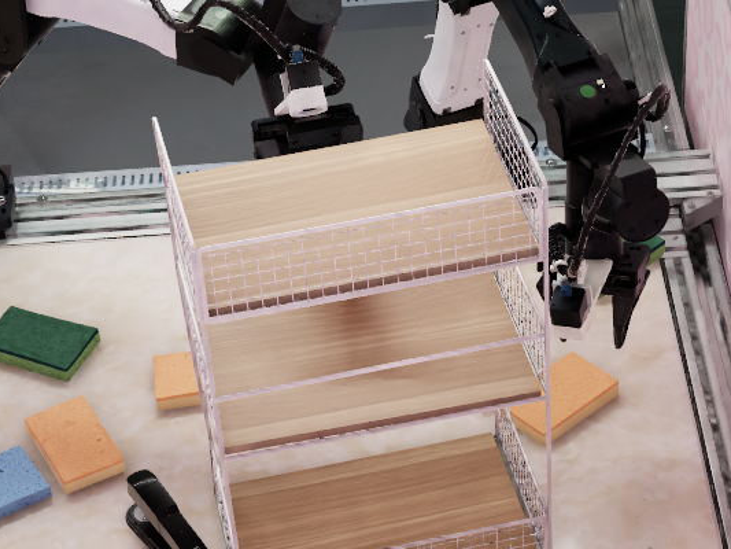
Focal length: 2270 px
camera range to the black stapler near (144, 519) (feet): 7.4
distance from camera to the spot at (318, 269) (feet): 6.3
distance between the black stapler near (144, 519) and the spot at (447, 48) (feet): 2.0
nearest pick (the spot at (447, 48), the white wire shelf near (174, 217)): white wire shelf near (174, 217)
